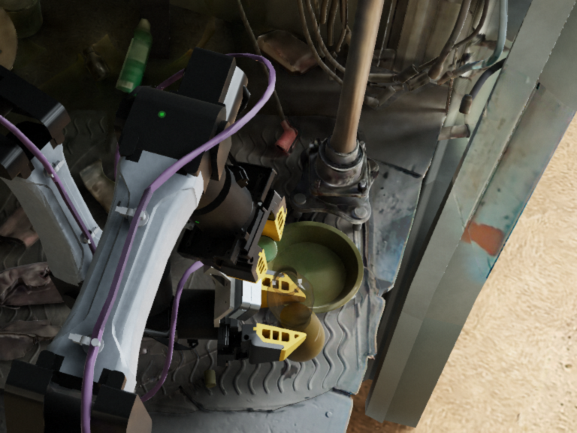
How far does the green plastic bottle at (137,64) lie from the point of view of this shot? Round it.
1.4 m
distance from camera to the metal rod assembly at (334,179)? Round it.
1.3 m
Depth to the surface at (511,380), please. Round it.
2.4 m
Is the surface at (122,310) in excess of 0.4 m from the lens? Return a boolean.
true
